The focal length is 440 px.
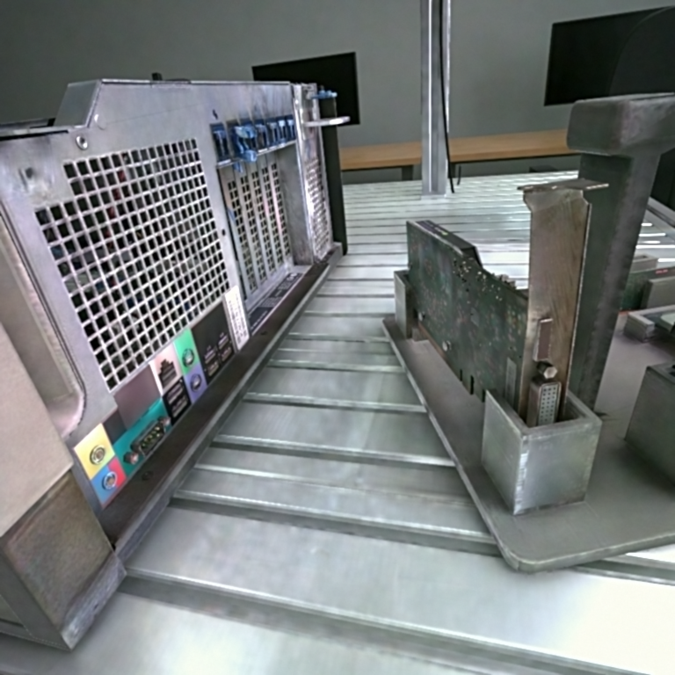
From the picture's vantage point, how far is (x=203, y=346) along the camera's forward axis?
247 mm

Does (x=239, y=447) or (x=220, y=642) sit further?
(x=239, y=447)

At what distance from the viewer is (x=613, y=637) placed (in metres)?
0.138

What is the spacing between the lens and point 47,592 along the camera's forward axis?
13.9 centimetres

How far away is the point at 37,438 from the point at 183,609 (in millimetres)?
82

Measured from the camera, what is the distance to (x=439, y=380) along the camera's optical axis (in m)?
0.258

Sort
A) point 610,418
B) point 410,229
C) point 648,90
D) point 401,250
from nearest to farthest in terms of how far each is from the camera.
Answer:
point 610,418, point 410,229, point 401,250, point 648,90

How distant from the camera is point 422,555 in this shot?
0.555 ft

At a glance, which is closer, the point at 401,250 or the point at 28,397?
the point at 28,397

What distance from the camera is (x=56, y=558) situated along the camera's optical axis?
0.142m

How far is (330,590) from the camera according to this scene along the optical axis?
0.161 m

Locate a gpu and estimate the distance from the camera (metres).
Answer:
(455, 279), 0.211 metres

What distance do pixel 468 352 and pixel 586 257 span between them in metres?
0.064

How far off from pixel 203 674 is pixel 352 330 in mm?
236

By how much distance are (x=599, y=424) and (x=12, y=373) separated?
19.0 centimetres

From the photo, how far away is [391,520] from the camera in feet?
0.605

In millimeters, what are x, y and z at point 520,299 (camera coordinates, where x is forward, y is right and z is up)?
(153, 64, 13)

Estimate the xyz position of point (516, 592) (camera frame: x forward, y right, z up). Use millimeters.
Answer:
(153, 62, -89)
